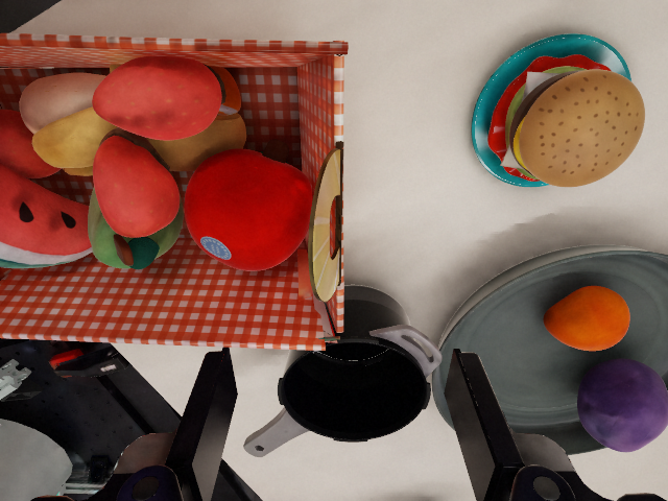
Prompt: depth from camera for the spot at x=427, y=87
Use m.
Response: 0.269 m

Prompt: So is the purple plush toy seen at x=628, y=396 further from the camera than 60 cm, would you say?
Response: no

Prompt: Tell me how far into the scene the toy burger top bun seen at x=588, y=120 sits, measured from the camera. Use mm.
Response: 213 mm

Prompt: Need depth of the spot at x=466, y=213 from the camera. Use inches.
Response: 12.4 in

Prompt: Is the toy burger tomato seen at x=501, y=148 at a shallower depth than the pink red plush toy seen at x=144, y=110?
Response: no

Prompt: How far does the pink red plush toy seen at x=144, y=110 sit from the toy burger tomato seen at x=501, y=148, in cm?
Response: 21.6 cm

